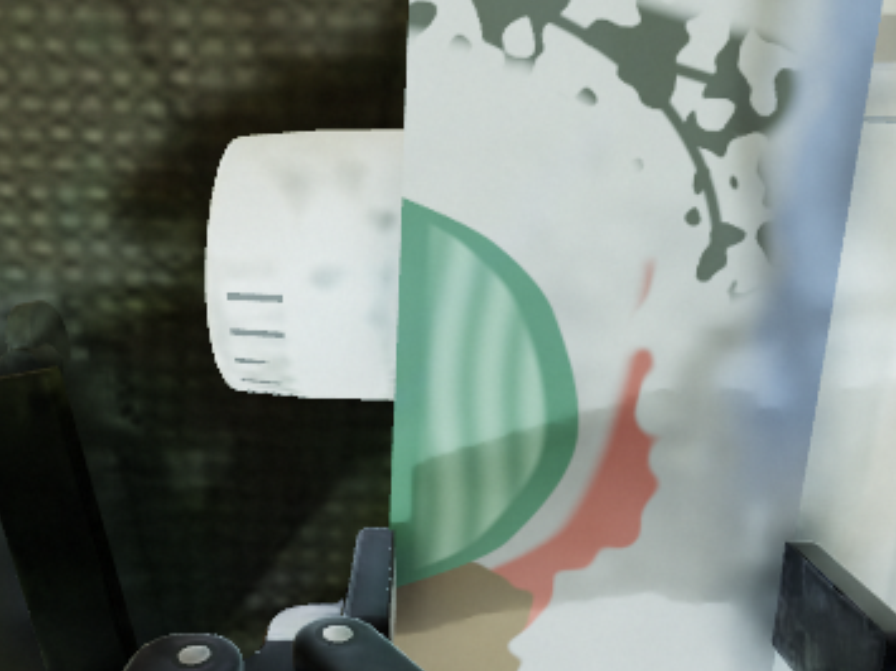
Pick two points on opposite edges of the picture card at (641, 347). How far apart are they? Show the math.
True span: about 7.7 cm
Edges: (396, 336), (824, 356)
Span in pixels = sqrt((824 - 396)^2 + (356 - 336)^2) = 428 px
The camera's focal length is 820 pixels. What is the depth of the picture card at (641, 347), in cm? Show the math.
Depth = focal length * true span / span in pixels = 820 * 7.7 / 428 = 14.8 cm
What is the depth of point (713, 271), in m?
0.14
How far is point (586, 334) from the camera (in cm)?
14.5
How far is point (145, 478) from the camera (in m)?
0.81
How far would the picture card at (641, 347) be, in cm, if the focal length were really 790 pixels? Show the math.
Depth = focal length * true span / span in pixels = 790 * 7.7 / 428 = 14.2 cm
